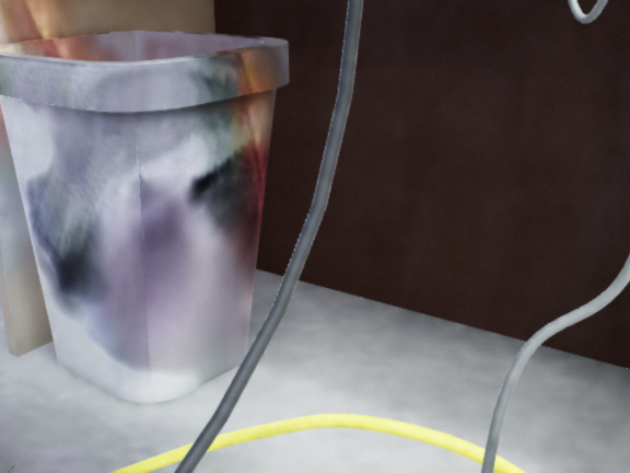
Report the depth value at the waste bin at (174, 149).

791 millimeters

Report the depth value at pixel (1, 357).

1025 millimeters

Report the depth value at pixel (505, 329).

1065 millimeters

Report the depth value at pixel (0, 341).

1068 millimeters

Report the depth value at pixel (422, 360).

1007 millimeters

